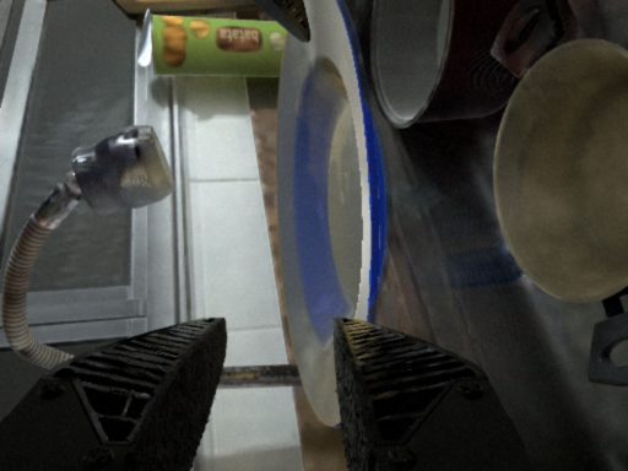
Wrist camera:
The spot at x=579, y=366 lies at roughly 17.4 inches from the camera.
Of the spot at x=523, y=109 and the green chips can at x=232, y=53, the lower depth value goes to the spot at x=523, y=109.
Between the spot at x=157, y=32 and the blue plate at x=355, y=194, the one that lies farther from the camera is the spot at x=157, y=32.
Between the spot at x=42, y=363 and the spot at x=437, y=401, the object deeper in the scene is the spot at x=42, y=363.
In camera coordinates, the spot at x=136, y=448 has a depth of 3.4 inches.
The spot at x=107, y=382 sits 4.1 inches from the camera.
